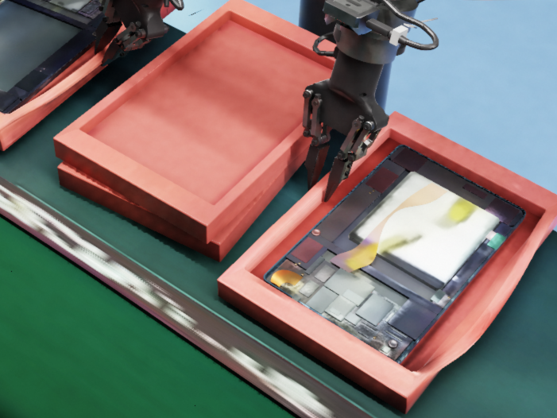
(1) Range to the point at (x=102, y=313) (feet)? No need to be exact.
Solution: The point at (x=102, y=313) sits about 4ft away.
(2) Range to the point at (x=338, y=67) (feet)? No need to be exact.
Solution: The point at (x=338, y=67) sits about 4ft away.
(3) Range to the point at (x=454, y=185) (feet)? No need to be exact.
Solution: The point at (x=454, y=185) sits about 4ft away.
